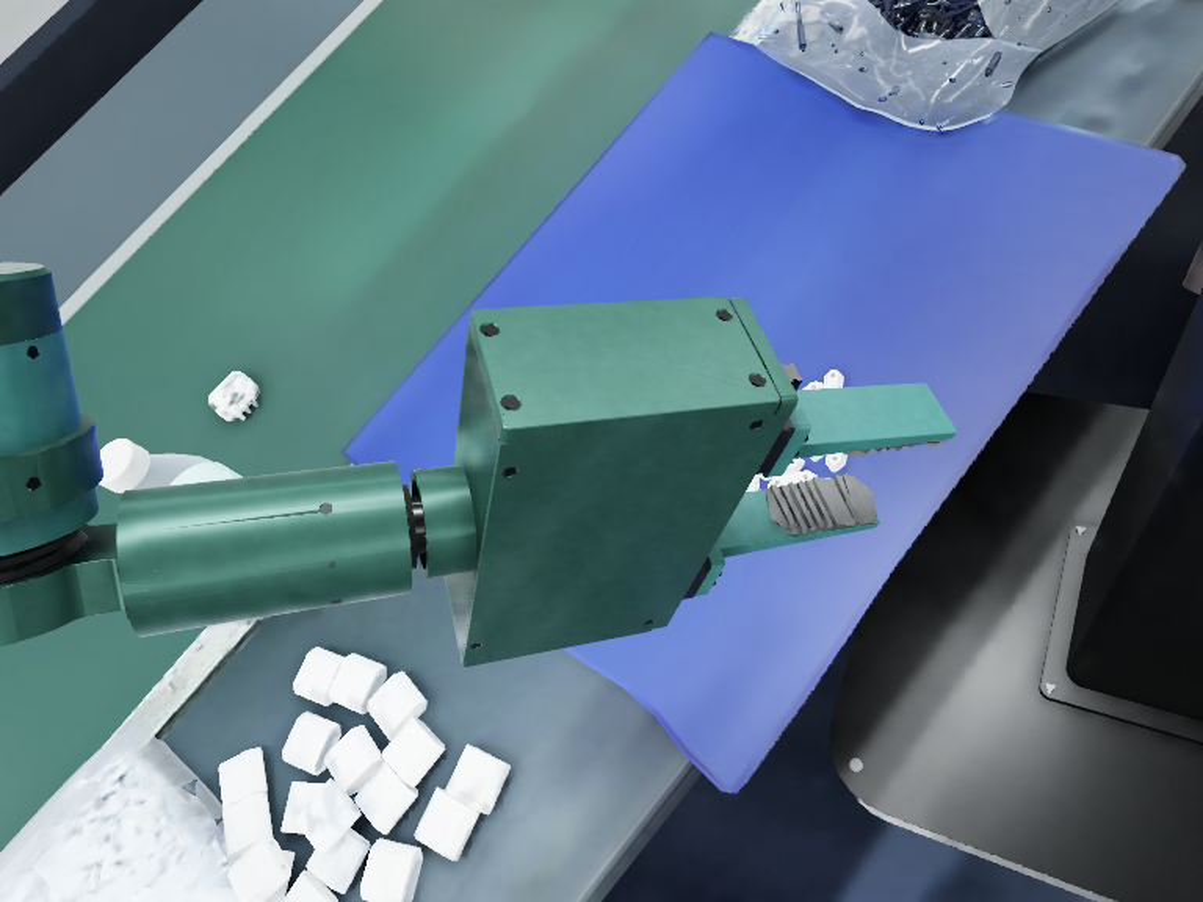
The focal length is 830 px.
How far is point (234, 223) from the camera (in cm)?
92.3
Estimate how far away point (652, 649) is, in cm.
53.9
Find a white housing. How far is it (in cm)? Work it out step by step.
Location: (473, 764)
Edges: (456, 768), (500, 790)
Size in the image = sqrt((500 - 456)^2 + (790 - 768)^2) = 49 px
Actual size: about 3.3 cm
Depth = focal length * actual size / size in the image = 830 * 3.3 / 49 = 55.9 cm
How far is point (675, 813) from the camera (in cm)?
120.0
